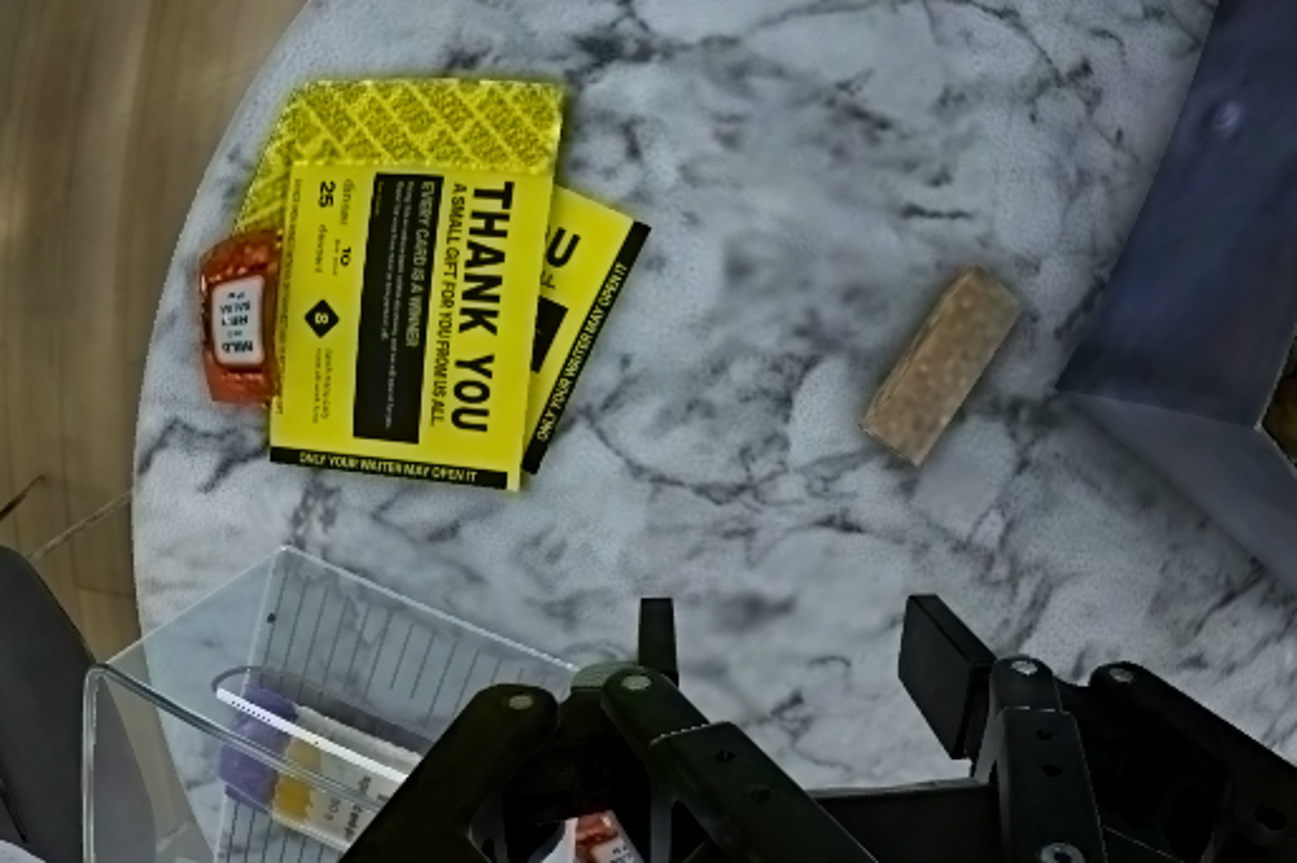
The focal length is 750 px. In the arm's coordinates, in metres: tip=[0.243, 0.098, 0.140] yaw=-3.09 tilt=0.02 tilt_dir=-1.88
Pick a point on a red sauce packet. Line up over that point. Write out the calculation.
Red sauce packet: pixel (233, 283)
Going straight down, the gripper lands at: (725, 502)
Error right in the picture ≈ -0.186 m
Error up in the picture ≈ 0.090 m
Picture right, in the arm's axes = (cos(yaw), sin(yaw)) = (cos(-3.09), sin(-3.09)) = (-0.999, -0.052)
Picture up, in the arm's axes = (-sin(yaw), cos(yaw)) = (0.052, -0.999)
Move = error right × picture right + error up × picture up = -0.186 × (-0.999, -0.052) + 0.090 × (0.052, -0.999) = (0.190, -0.080) m
New position = tip + move = (0.243, 0.098) + (0.190, -0.080) = (0.433, 0.018) m
Length of the move = √(0.190² + (-0.080)²) = 0.206 m
Lined up before moving (within 0.02 m)? 0.206 ≥ 0.02, so no
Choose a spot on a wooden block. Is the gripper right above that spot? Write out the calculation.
Wooden block: pixel (912, 394)
Going straight down, the gripper lands at: (725, 502)
Error right in the picture ≈ 0.066 m
Error up in the picture ≈ 0.044 m
Picture right, in the arm's axes = (cos(yaw), sin(yaw)) = (cos(-3.09), sin(-3.09)) = (-0.999, -0.052)
Picture up, in the arm's axes = (-sin(yaw), cos(yaw)) = (0.052, -0.999)
Move = error right × picture right + error up × picture up = 0.066 × (-0.999, -0.052) + 0.044 × (0.052, -0.999) = (-0.064, -0.047) m
New position = tip + move = (0.243, 0.098) + (-0.064, -0.047) = (0.179, 0.051) m
Length of the move = √((-0.064)² + (-0.047)²) = 0.079 m
Lined up (within 0.02 m)? 0.079 ≥ 0.02, so no
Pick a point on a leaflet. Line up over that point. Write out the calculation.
Leaflet: pixel (566, 321)
Going straight down, the gripper lands at: (725, 502)
Error right in the picture ≈ -0.059 m
Error up in the picture ≈ 0.067 m
Picture right, in the arm's axes = (cos(yaw), sin(yaw)) = (cos(-3.09), sin(-3.09)) = (-0.999, -0.052)
Picture up, in the arm's axes = (-sin(yaw), cos(yaw)) = (0.052, -0.999)
Move = error right × picture right + error up × picture up = -0.059 × (-0.999, -0.052) + 0.067 × (0.052, -0.999) = (0.062, -0.064) m
New position = tip + move = (0.243, 0.098) + (0.062, -0.064) = (0.305, 0.034) m
Length of the move = √(0.062² + (-0.064)²) = 0.089 m
Lined up before moving (within 0.02 m)? 0.089 ≥ 0.02, so no
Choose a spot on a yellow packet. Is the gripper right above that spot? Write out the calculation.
Yellow packet: pixel (392, 266)
Going straight down, the gripper lands at: (725, 502)
Error right in the picture ≈ -0.122 m
Error up in the picture ≈ 0.090 m
Picture right, in the arm's axes = (cos(yaw), sin(yaw)) = (cos(-3.09), sin(-3.09)) = (-0.999, -0.052)
Picture up, in the arm's axes = (-sin(yaw), cos(yaw)) = (0.052, -0.999)
Move = error right × picture right + error up × picture up = -0.122 × (-0.999, -0.052) + 0.090 × (0.052, -0.999) = (0.127, -0.084) m
New position = tip + move = (0.243, 0.098) + (0.127, -0.084) = (0.370, 0.014) m
Length of the move = √(0.127² + (-0.084)²) = 0.152 m
Lined up (within 0.02 m)? 0.152 ≥ 0.02, so no
